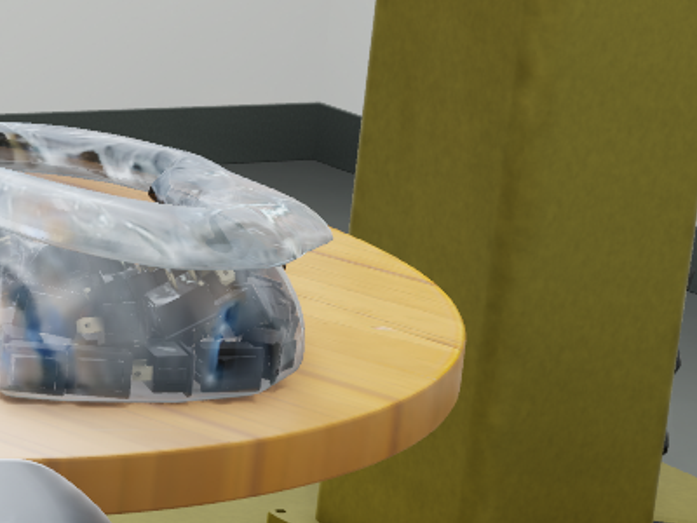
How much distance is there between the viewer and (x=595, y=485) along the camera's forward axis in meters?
1.677

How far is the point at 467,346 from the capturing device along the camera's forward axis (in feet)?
5.328

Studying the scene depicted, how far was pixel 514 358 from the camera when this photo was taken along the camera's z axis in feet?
5.300

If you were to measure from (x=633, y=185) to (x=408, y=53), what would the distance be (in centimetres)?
13.9

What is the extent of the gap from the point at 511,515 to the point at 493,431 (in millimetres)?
51

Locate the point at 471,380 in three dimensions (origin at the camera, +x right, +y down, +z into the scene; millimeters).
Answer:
(65, 63, 1623)

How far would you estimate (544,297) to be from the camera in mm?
1617

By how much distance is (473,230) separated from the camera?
5.301 feet

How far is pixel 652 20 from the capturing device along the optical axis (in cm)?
161.6

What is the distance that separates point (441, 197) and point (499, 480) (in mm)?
152

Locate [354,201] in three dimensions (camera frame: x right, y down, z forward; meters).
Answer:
(0.003, -0.033, 1.693)

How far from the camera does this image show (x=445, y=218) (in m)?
1.633

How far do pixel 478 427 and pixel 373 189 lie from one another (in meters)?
0.148

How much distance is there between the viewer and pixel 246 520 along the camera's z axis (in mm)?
1760

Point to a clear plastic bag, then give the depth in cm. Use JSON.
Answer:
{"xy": [54, 208], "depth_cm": 98.3}
